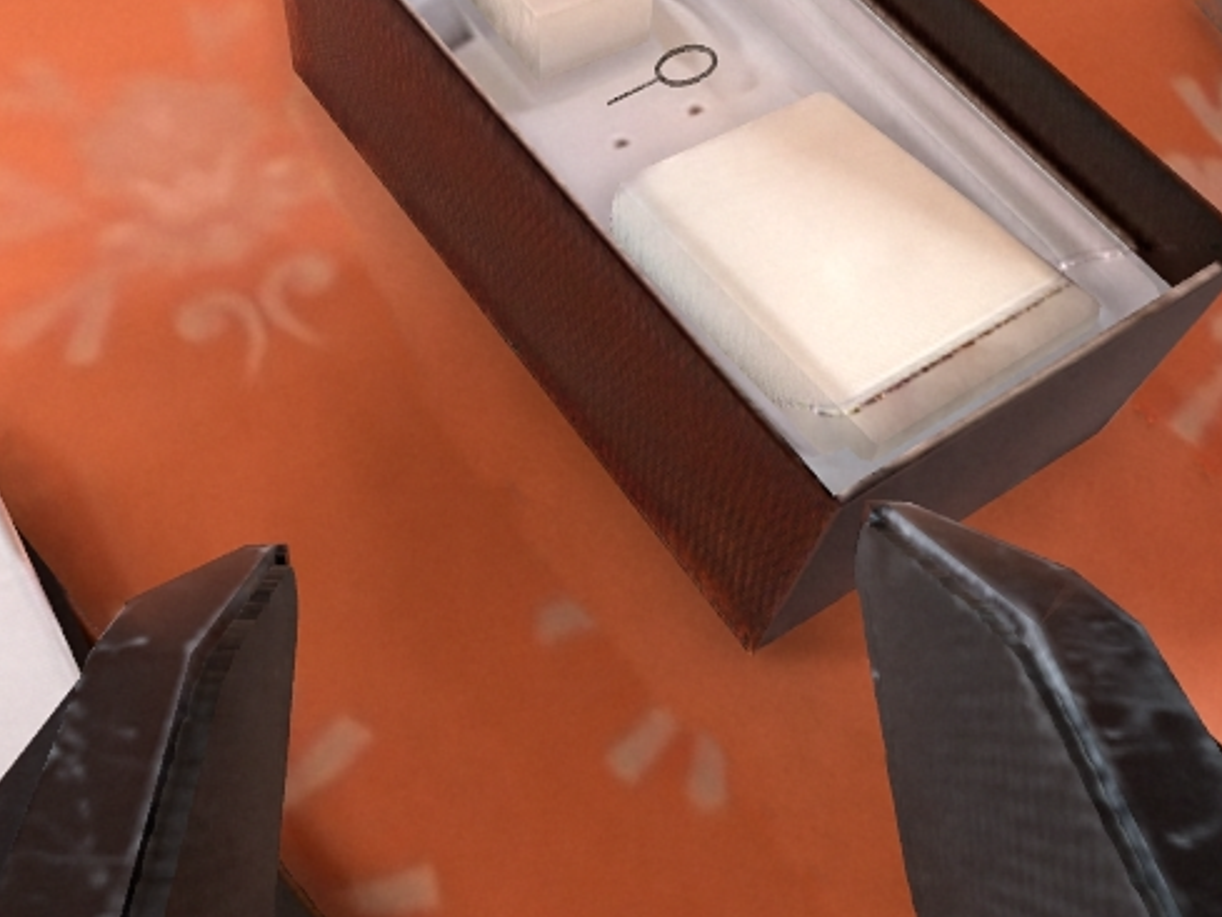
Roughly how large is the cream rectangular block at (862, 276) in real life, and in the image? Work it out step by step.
True span ≈ 7.1 cm
Opposite edges: (724, 133), (977, 396)
Span in pixels = √((977 − 724)² + (396 − 133)²) = 365 px
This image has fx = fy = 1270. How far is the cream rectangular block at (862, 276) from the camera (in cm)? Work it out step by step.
Distance from the camera = focal length × true span ÷ span in pixels = 1270 × 7.1 ÷ 365 = 24.7 cm
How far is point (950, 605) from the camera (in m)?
0.081
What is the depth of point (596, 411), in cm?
25.1
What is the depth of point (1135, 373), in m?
0.241
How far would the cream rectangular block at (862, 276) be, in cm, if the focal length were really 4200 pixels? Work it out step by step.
Distance from the camera = focal length × true span ÷ span in pixels = 4200 × 7.1 ÷ 365 = 81.7 cm
